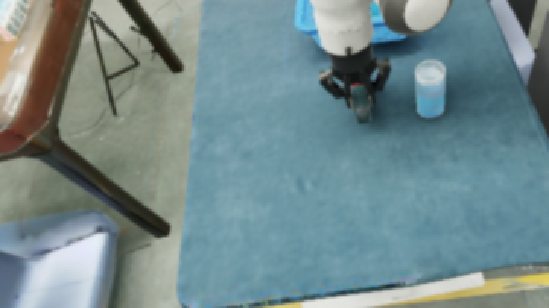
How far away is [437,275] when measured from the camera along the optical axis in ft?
2.142

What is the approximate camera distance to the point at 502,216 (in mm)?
670

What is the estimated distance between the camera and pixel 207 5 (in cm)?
124.4

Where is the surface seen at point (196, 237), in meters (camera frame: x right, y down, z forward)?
(-0.146, 0.161, 0.841)

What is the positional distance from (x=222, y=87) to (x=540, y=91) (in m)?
0.765

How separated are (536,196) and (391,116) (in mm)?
315

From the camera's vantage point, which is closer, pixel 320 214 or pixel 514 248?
pixel 514 248

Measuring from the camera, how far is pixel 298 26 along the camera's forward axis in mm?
936

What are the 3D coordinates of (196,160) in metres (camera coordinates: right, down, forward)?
(-0.161, 0.015, 0.950)

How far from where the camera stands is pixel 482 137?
0.763 metres

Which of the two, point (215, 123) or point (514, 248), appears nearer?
point (514, 248)

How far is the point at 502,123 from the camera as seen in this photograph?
2.512 feet

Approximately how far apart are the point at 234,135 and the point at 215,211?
18.1cm

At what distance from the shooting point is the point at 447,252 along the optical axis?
667 mm

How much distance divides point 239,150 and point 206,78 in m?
0.249

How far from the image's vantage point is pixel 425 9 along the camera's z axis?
54.9cm

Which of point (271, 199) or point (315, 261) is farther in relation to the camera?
point (271, 199)
